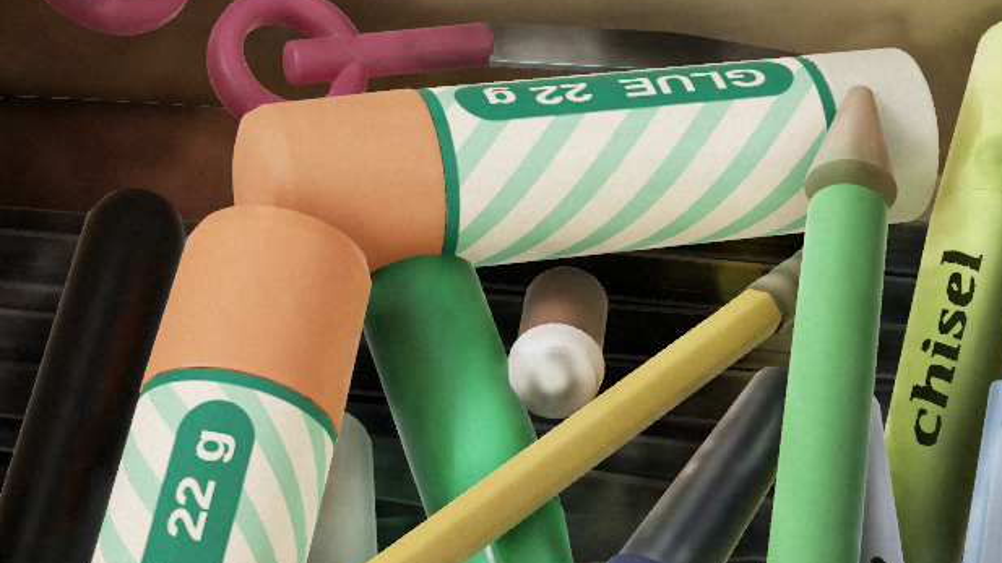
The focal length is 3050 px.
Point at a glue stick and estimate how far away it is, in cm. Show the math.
Pixel: (624, 158)
Opposite edges: (672, 66), (688, 244)
Size in the image = sqrt((688 - 672)^2 + (244 - 66)^2) = 179 px
True size: about 2.6 cm
Distance = focal length * true size / size in the image = 3050 * 2.6 / 179 = 44.3 cm
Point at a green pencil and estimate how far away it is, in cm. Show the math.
Pixel: (824, 348)
Opposite edges: (791, 353), (876, 361)
Size in the image = sqrt((876 - 791)^2 + (361 - 353)^2) = 85 px
True size: about 1.2 cm
Distance = focal length * true size / size in the image = 3050 * 1.2 / 85 = 43.1 cm
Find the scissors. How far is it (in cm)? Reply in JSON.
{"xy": [348, 55], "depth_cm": 46.0}
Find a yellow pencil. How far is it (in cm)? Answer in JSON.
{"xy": [561, 451], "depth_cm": 40.4}
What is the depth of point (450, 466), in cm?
40.9
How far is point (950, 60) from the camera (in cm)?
49.0
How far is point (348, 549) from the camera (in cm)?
40.5
